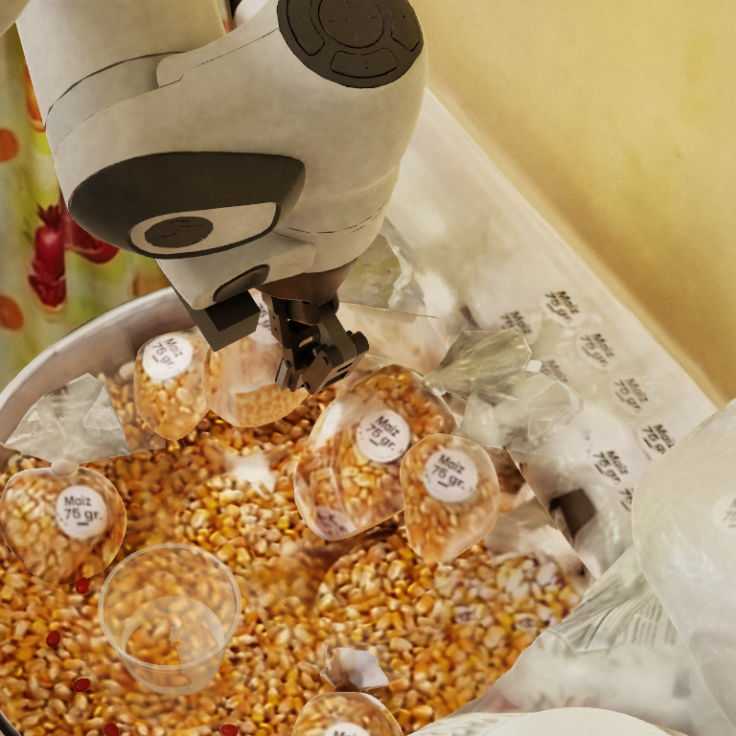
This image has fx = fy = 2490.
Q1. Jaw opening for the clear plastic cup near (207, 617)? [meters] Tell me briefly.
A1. 0.08 m

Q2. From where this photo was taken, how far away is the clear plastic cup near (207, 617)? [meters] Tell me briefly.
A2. About 1.40 m.

